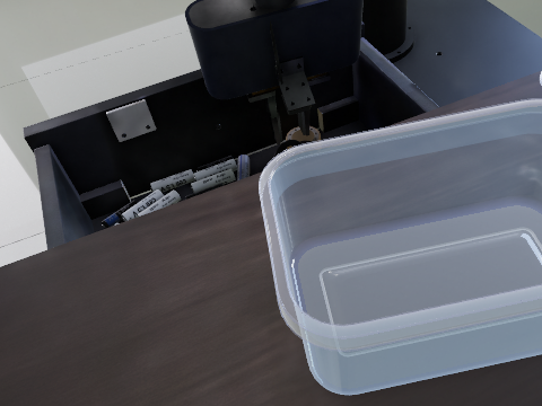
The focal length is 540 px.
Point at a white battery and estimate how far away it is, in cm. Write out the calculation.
Position in the image: (225, 179)
Edges: (192, 188), (233, 174)
Apparent size = √((233 - 192)² + (188 - 174)²) = 43 px
Real size ≈ 4.9 cm
Depth = focal length × real size / apparent size = 540 × 4.9 / 43 = 61.5 cm
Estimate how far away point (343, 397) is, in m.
0.268
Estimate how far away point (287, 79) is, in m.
0.514
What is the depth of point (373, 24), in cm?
97.2
